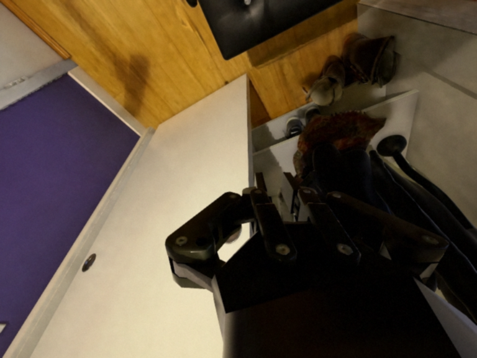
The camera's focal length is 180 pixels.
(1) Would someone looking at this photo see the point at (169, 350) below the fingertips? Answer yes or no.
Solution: Yes.
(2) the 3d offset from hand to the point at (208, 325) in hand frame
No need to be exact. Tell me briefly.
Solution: Looks like 8 cm to the left, 29 cm down and 2 cm forward.
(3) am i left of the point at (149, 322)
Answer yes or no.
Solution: No
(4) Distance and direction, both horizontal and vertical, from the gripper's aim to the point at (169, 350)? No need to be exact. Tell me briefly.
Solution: That's 16 cm to the left and 34 cm down.
